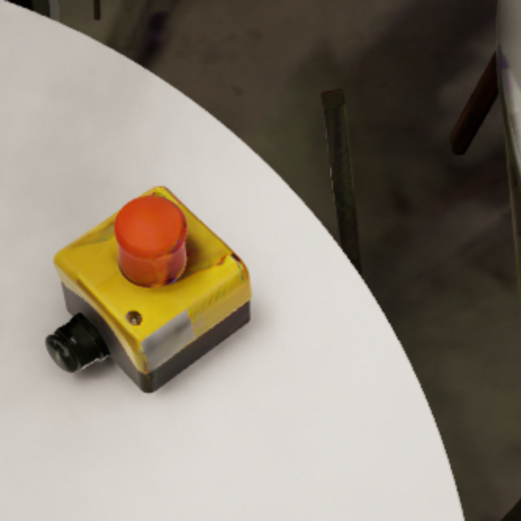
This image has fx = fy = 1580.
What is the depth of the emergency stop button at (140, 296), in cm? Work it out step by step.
Physical size ~ 11.1 cm
Endpoints: (53, 361), (219, 238)
Size in the image = sqrt((219 - 53)**2 + (361 - 238)**2) = 207 px
Distance from the camera = focal length * physical size / size in the image = 1580 * 11.1 / 207 = 84.7 cm
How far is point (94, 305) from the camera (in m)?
0.836
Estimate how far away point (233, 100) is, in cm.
186.7
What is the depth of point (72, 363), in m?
0.848
